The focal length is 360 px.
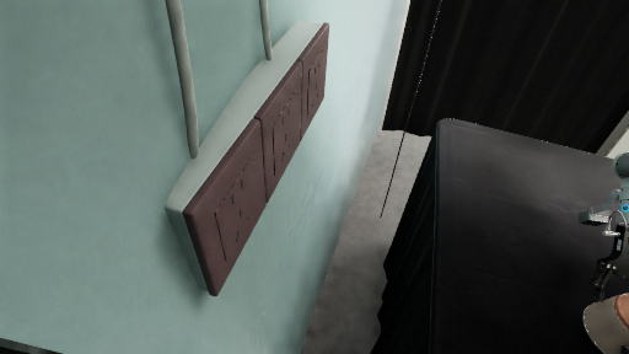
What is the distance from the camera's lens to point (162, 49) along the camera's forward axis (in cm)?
16.0

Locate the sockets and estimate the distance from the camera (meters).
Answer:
[296,75], 0.287 meters

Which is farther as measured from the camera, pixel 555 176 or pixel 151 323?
pixel 555 176

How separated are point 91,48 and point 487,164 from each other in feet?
3.683

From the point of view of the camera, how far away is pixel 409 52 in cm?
203.9

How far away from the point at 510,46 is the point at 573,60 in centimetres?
30.9

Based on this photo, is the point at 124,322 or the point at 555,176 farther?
the point at 555,176

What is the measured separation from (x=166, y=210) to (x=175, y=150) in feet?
0.102

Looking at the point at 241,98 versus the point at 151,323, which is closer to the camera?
the point at 151,323

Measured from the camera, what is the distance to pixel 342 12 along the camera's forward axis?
24.00 inches

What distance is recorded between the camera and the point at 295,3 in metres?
0.367

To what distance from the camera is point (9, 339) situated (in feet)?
0.289

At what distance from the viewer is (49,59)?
103 millimetres

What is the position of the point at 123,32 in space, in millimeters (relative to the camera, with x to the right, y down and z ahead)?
(-70, -53, 133)

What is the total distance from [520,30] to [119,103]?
7.102 ft

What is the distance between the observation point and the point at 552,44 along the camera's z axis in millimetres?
1834

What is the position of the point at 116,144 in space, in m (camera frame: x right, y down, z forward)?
(-0.076, -0.012, 0.137)

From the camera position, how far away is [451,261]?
2.669ft
